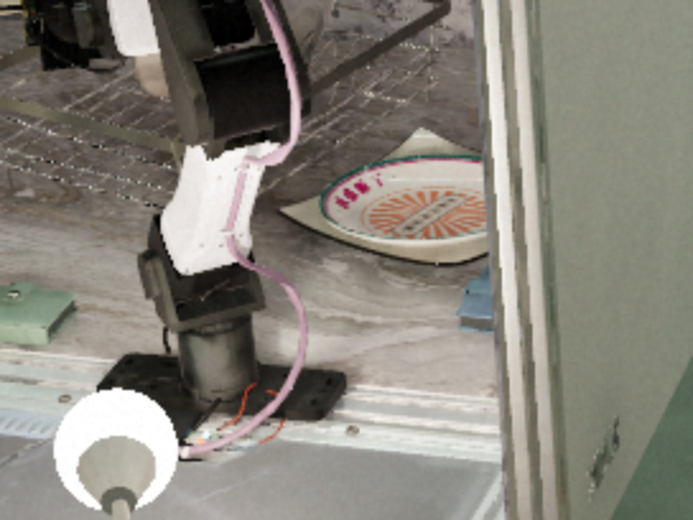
how far is the white plate located at (378,200) from the wire dish rack located at (87,123) in real life
Roughly is fine. About 28cm.
how far is pixel (620,335) from pixel (673,240) in real life
Roughly is fine. About 18cm.
how far is pixel (668,307) from pixel (192,72) in real life
Roughly is fine. About 56cm.
how far is pixel (510,498) from pixel (16,335) in real life
Roughly is fine. About 62cm.
Quick one: depth of the wire dish rack located at (87,123)? Roughly is fine. About 268cm.
Distance of the white plate located at (378,200) from the lens? Roughly is fine. About 270cm.
Report the depth value at pixel (16,335). Roughly is fine. About 254cm.
Depth-wise, which is further back, pixel (192,72) or pixel (673,240)? Pixel (673,240).
